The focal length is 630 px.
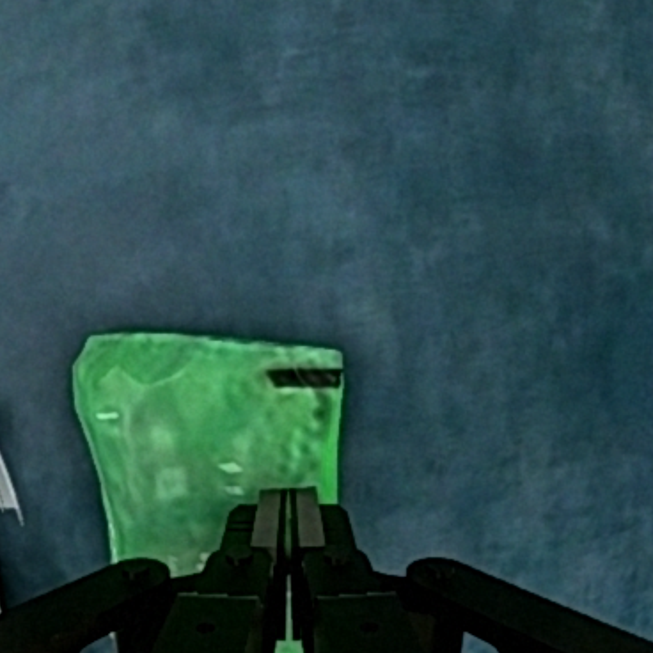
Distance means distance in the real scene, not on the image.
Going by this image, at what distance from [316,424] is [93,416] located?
0.054 meters

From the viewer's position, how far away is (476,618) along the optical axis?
0.294 feet

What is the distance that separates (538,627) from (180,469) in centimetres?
9.0

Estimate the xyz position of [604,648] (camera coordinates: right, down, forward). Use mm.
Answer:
(41, 46, 78)

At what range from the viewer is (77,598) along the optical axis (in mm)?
90

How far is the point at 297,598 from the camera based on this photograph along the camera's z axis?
0.381 ft

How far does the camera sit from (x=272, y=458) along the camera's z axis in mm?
144

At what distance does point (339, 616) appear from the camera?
81 millimetres

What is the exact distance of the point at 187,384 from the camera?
142 millimetres

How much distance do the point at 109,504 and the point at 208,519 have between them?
26 mm

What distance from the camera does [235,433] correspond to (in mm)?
144

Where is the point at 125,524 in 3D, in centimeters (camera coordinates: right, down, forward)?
(-5.0, 4.8, 14.5)

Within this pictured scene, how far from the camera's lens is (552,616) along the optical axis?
0.087 meters

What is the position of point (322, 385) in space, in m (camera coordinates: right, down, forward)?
(-0.001, 0.014, 0.145)

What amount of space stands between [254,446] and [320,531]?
0.030 meters

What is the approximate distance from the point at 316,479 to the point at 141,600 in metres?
0.062

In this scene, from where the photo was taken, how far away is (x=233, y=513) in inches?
5.50
